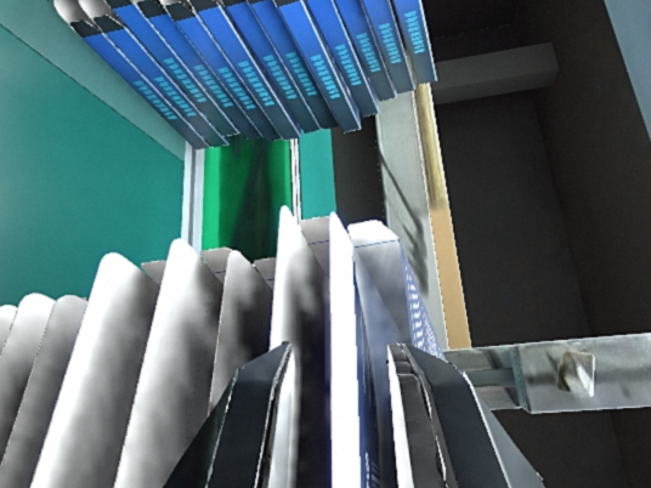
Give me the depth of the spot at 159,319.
0.143 m
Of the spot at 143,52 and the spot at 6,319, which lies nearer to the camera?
the spot at 6,319
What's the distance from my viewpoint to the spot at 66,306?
0.157 m
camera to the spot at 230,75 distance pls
0.358 m
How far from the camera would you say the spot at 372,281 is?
0.198 m
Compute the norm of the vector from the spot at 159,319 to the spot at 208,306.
0.030 m
